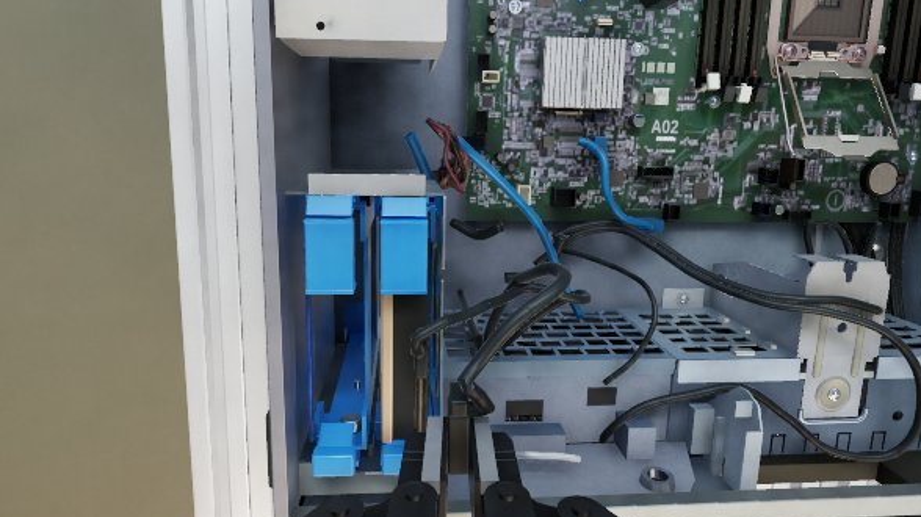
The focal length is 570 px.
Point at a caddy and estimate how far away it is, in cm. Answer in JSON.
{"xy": [343, 445], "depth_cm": 23.6}
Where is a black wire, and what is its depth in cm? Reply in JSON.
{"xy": [492, 304], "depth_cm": 22.7}
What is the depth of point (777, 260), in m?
0.40
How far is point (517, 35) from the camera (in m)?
0.35
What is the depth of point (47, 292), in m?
1.18
